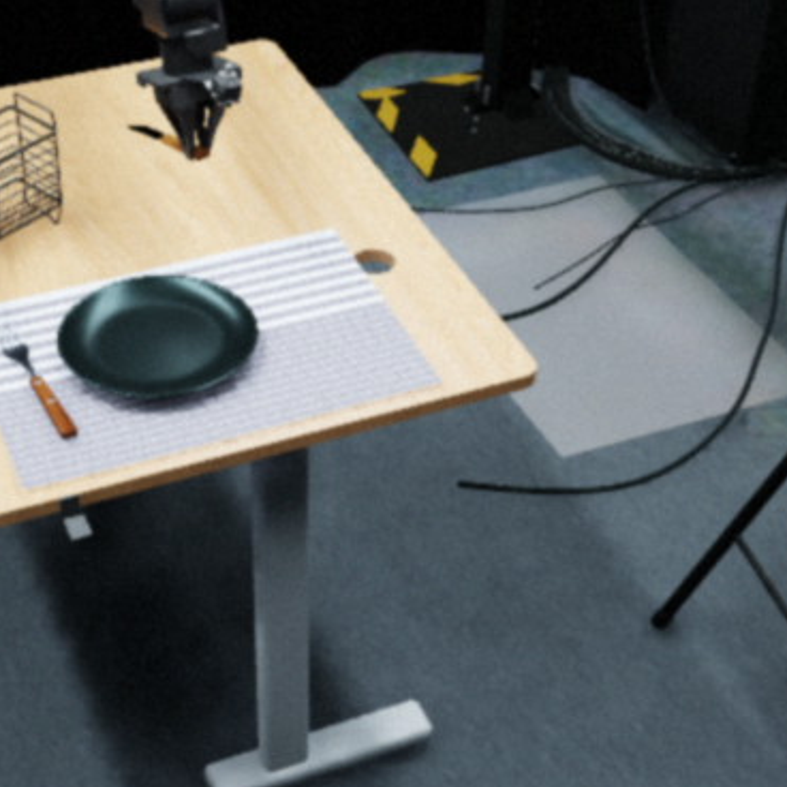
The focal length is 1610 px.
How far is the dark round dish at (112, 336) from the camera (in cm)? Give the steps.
True span ~ 21.1 cm
Opposite edges: (57, 335), (258, 335)
Span in pixels = 258 - 57 = 201 px
Distance from the camera = focal length * true span / span in pixels = 1610 * 21.1 / 201 = 169.0 cm
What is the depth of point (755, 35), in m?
2.96
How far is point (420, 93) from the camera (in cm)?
339.8
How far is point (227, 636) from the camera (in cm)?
227.0
